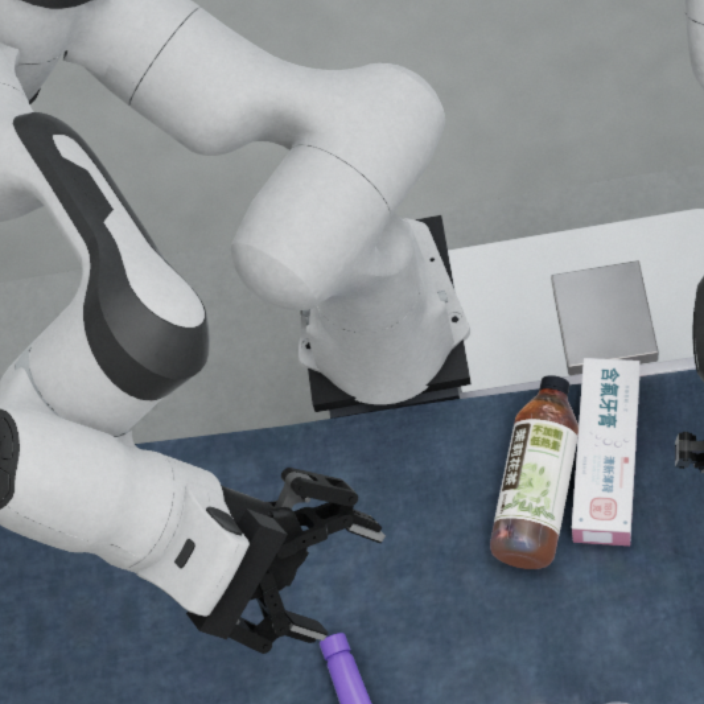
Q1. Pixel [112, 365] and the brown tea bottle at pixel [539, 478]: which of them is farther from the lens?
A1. brown tea bottle at pixel [539, 478]

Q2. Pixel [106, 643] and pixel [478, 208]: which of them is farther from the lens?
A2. pixel [478, 208]

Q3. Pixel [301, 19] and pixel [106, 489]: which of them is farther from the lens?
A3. pixel [301, 19]

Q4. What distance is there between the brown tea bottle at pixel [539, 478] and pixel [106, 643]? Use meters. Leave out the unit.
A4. 0.48

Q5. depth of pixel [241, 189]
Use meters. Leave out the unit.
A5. 2.89

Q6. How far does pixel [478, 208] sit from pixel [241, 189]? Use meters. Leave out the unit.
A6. 0.40

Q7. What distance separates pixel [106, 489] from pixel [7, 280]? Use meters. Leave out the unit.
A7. 1.73

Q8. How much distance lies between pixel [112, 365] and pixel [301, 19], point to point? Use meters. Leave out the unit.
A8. 1.90

